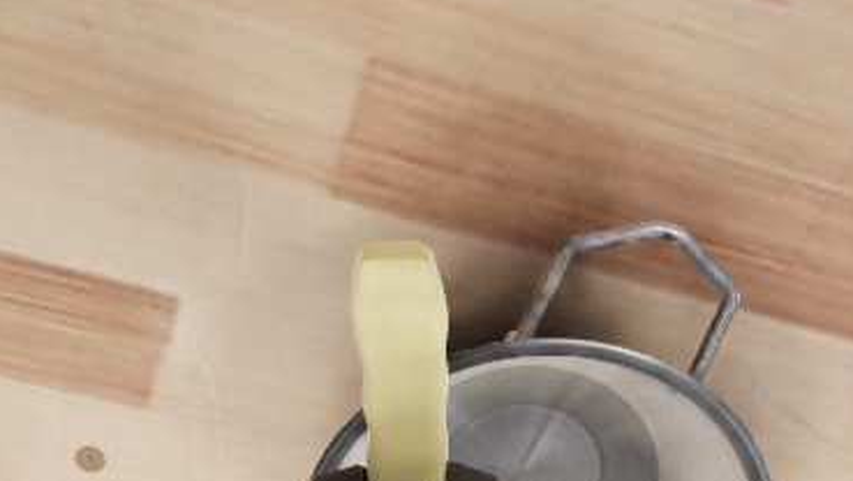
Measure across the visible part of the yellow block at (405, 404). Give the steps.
True span ≈ 1.3 cm
Edges: (362, 404), (445, 404)
Apparent span = 445 − 362 = 83 px
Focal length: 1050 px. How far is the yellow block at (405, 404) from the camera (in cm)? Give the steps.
Depth = focal length × true span ÷ apparent span = 1050 × 1.3 ÷ 83 = 16.4 cm
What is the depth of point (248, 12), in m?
0.20
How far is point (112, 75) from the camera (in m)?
0.20
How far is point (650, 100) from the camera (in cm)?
20.7
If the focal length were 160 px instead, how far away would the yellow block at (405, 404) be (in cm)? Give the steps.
Depth = focal length × true span ÷ apparent span = 160 × 1.3 ÷ 83 = 2.5 cm
